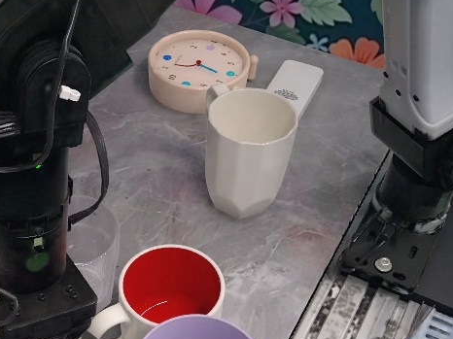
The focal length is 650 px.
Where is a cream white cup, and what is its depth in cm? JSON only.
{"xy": [251, 138], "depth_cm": 67.4}
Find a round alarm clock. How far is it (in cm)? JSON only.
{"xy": [197, 60], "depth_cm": 79.3}
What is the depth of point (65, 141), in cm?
32.2
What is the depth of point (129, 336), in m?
0.535
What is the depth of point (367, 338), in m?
0.583
